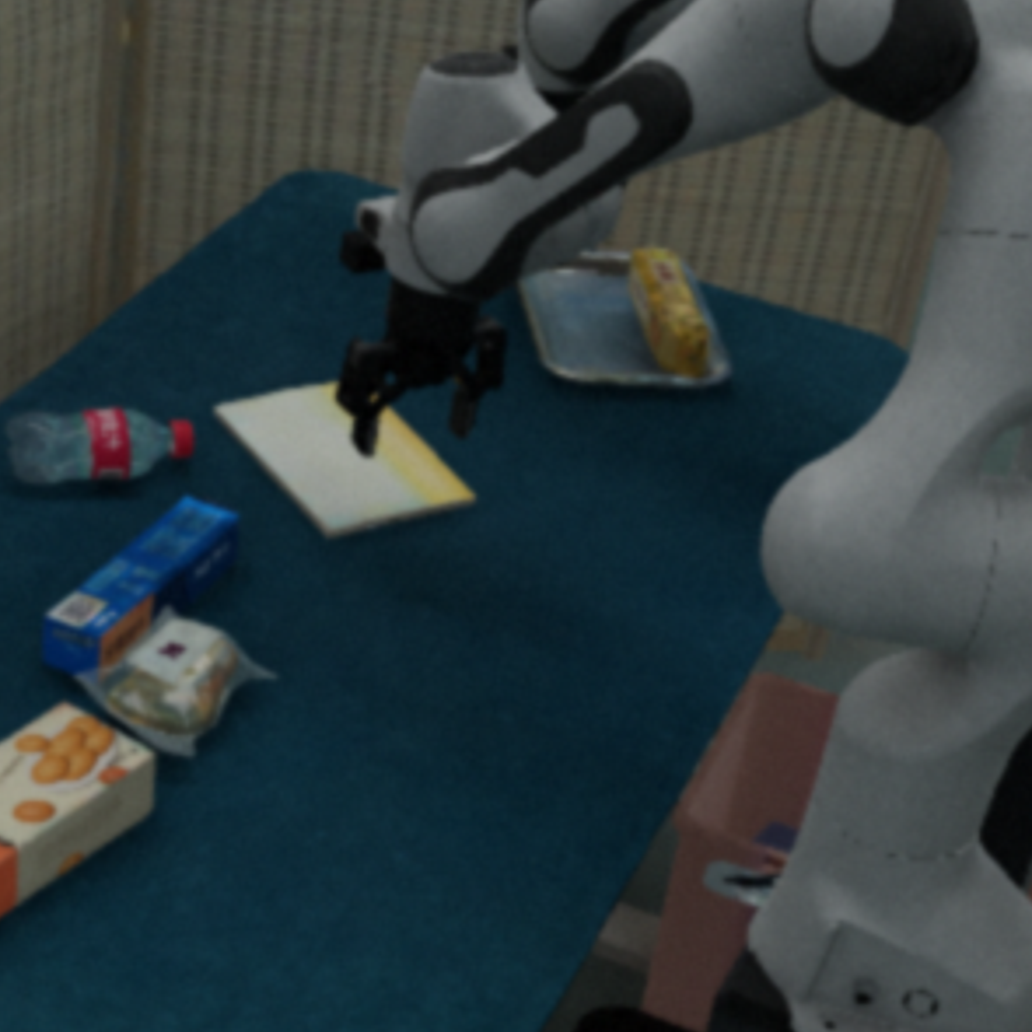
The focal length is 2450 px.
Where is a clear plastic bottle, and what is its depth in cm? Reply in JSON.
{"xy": [64, 439], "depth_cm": 206.2}
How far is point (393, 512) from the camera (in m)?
2.095
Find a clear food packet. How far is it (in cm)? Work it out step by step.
Position in the image: (159, 694)
Edge pixels: (138, 640), (216, 721)
Span in the image = √((216 − 138)² + (721 − 640)²) = 112 px
Physical span ≈ 8.6 cm
Distance = focal length × physical span / span in the image = 2450 × 8.6 / 112 = 188.1 cm
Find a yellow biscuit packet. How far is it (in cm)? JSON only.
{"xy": [669, 334], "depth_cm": 233.2}
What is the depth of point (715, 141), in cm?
166.0
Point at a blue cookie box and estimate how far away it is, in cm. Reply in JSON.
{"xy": [138, 596], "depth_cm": 189.9}
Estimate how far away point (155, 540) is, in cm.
196.3
